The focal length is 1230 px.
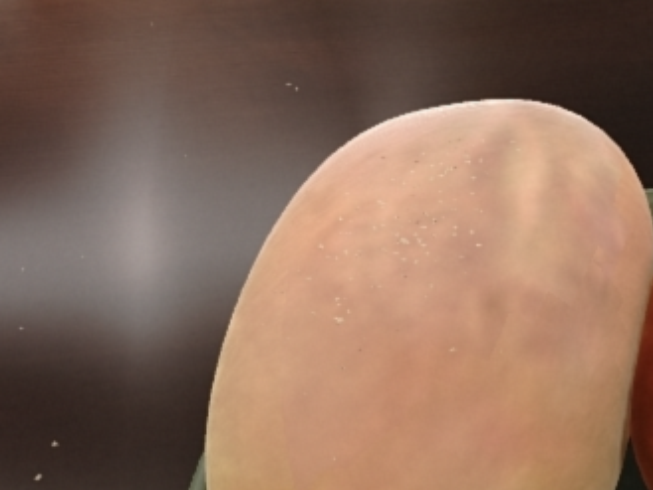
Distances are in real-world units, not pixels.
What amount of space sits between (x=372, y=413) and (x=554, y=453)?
24 mm

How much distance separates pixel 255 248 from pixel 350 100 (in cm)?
11.6

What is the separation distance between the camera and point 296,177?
352 millimetres

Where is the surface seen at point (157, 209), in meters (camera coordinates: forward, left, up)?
(0.332, 0.046, 0.010)

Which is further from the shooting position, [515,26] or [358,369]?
[515,26]

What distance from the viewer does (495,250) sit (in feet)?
0.544

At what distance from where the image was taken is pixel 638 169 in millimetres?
355

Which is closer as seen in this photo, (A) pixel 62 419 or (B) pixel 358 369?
(B) pixel 358 369

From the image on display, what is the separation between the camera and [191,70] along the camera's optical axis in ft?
1.455

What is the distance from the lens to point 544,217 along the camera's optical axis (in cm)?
17.0

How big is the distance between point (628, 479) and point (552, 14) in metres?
0.317

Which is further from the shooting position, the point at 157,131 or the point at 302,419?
the point at 157,131

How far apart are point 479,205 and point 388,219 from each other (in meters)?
0.013

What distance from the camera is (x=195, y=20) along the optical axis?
504mm

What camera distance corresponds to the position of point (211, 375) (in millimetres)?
256

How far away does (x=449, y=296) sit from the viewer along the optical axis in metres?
0.163

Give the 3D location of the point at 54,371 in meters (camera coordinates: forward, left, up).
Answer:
(0.257, 0.057, -0.027)

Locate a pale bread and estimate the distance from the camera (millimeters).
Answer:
(453, 371), 159 millimeters
